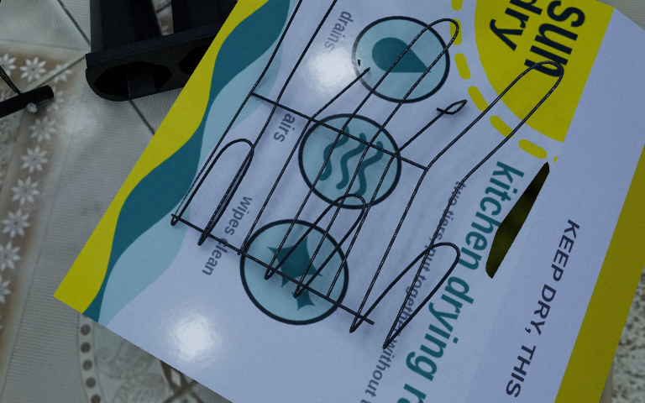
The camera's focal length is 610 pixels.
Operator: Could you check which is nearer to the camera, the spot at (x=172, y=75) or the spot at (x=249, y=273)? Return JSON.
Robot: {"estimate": "spot at (x=249, y=273)"}
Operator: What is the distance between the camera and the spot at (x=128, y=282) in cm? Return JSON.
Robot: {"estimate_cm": 36.4}
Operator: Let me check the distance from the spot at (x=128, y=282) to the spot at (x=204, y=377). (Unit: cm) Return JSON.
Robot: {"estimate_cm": 7.3}
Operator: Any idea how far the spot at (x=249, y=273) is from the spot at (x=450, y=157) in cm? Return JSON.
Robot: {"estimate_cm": 14.2}
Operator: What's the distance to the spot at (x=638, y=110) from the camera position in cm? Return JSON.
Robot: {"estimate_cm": 39.7}
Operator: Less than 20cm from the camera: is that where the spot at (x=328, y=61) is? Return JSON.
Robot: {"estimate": false}
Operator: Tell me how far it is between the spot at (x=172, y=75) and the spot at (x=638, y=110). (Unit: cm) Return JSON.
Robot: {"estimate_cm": 34.1}
